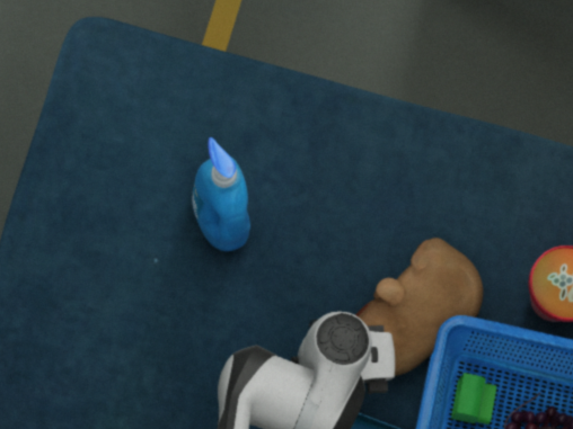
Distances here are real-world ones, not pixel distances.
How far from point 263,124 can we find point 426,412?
53.9 cm

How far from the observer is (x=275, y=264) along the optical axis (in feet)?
11.893

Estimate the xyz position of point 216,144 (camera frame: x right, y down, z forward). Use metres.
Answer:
(-0.102, -0.101, 3.376)

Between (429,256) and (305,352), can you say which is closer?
(305,352)

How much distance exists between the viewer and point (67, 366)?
3565mm

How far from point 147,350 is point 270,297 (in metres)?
0.207

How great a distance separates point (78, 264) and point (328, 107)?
0.468 m

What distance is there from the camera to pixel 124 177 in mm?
3642

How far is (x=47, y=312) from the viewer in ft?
11.754

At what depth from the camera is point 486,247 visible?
3.655 metres

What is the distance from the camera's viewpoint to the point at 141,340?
3.582 metres

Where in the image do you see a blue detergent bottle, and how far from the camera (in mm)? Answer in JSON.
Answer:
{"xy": [231, 219], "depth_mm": 3463}

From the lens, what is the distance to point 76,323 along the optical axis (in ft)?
11.750

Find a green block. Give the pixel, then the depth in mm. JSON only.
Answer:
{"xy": [473, 396], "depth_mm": 3527}

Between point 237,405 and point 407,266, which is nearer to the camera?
point 237,405

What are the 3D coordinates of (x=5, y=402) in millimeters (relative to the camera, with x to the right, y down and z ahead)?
(-428, 286, 3545)

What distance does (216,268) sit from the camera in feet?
11.866

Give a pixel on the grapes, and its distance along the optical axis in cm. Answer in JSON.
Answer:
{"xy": [513, 428], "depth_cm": 355.0}

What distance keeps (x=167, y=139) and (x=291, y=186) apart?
208 millimetres
